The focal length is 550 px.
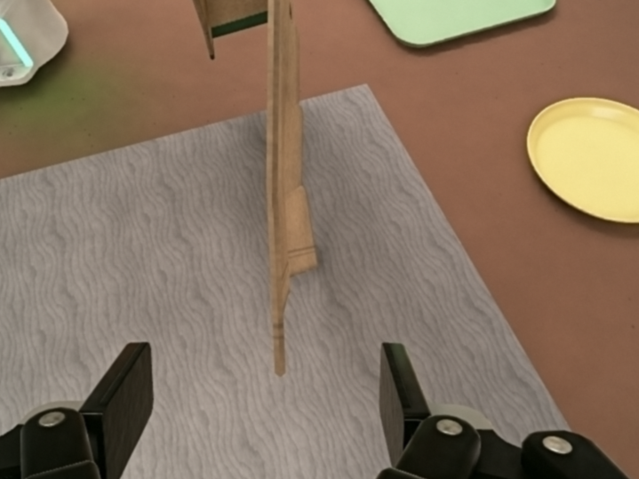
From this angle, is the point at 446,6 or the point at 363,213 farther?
the point at 446,6

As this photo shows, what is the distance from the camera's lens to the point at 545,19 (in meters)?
0.832

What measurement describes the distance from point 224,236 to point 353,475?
0.734 ft

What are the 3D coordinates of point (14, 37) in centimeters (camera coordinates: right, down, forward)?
(-38.4, -25.4, 66.4)

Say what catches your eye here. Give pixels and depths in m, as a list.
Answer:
- yellow plate (588, 172): 0.687 m

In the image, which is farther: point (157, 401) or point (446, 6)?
point (446, 6)

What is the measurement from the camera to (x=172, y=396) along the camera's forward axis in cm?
43.2

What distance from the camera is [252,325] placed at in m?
0.463

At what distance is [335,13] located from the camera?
824 millimetres

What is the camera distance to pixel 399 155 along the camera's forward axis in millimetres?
557

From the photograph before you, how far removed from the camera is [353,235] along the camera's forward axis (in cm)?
51.0

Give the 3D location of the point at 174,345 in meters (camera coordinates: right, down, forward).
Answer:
(-0.119, 0.086, 0.452)

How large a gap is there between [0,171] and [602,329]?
70.7 cm

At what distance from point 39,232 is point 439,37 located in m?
0.600

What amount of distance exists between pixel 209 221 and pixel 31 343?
0.588 ft

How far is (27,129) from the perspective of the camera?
69.1 cm

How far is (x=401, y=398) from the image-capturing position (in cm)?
12.6

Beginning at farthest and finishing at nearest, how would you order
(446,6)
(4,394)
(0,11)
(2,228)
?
(446,6), (0,11), (2,228), (4,394)
